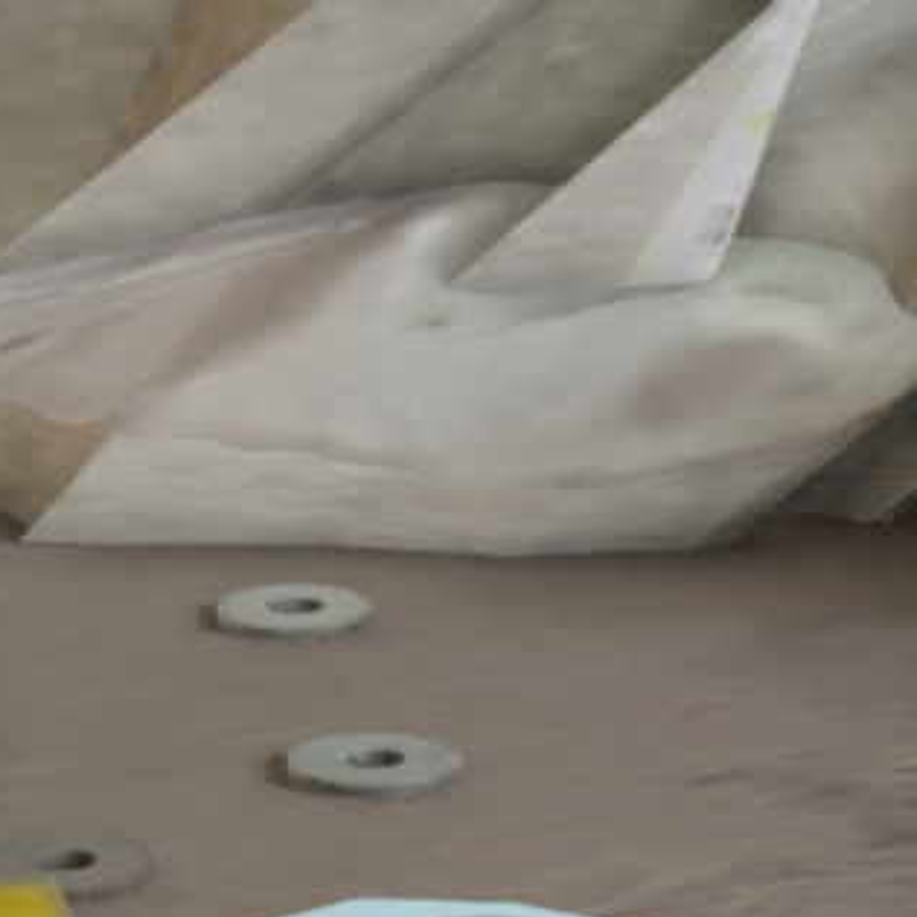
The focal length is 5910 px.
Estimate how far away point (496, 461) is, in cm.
103.2
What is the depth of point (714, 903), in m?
0.85
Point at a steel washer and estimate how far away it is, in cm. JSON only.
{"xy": [339, 772], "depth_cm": 90.7}
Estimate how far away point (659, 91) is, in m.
1.09
